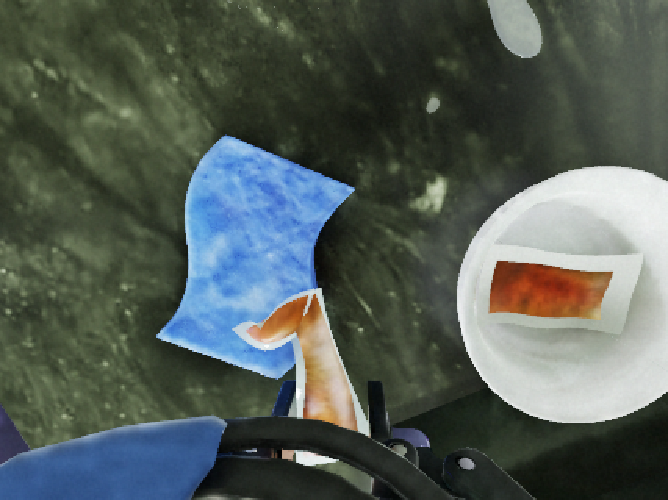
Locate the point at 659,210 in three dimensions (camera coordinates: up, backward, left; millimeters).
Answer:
(18, -158, -145)

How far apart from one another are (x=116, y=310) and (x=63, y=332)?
0.03m

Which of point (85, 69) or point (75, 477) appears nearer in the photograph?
point (75, 477)

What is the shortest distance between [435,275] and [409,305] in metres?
0.02

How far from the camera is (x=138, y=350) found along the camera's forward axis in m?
0.22

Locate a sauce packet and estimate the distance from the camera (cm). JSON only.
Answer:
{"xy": [507, 285], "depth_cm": 19.9}

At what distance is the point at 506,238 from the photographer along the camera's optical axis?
0.656ft

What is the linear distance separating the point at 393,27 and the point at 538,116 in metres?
0.09

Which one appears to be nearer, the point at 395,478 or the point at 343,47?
the point at 395,478

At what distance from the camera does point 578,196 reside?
7.04 inches

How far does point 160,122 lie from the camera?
201 millimetres

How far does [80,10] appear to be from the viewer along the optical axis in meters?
0.19

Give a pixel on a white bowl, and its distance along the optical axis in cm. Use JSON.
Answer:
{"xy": [538, 363], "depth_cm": 19.9}

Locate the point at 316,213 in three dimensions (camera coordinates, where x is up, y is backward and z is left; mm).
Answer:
(18, -187, 8)

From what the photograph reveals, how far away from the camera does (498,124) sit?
0.641ft

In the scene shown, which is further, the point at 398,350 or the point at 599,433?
the point at 599,433

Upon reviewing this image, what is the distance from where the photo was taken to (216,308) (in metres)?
0.20

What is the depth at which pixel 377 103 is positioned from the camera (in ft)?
0.64

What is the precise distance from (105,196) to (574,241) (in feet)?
0.84
